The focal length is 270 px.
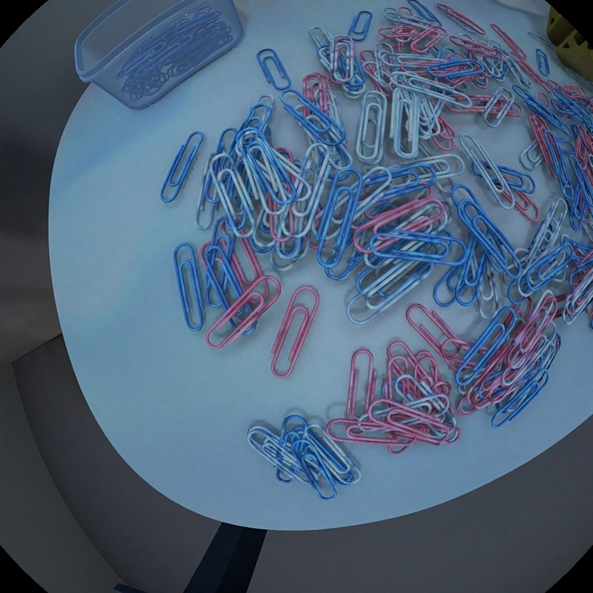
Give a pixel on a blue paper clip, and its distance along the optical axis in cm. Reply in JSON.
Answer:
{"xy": [531, 288], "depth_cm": 6.3}

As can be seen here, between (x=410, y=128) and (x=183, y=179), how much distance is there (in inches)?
3.18

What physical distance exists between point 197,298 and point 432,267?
0.076m

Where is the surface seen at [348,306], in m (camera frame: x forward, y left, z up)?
(0.076, -0.015, -0.003)

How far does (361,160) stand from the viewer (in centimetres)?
7.6

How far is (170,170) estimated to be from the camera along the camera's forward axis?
3.41 inches

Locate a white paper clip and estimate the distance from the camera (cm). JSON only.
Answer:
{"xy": [359, 132], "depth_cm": 7.3}

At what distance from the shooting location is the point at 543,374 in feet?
0.229

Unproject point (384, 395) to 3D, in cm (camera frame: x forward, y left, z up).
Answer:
(7.9, -2.9, -3.2)

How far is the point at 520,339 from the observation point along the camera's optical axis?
0.212ft

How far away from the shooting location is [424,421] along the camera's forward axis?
0.075m

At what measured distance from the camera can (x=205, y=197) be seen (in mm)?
86

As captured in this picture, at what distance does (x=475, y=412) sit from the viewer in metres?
0.074

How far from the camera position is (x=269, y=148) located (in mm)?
71

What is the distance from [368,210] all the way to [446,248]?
0.027 metres

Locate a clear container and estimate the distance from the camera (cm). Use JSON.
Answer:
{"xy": [183, 32], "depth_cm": 6.1}

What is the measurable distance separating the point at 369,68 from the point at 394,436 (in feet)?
0.450
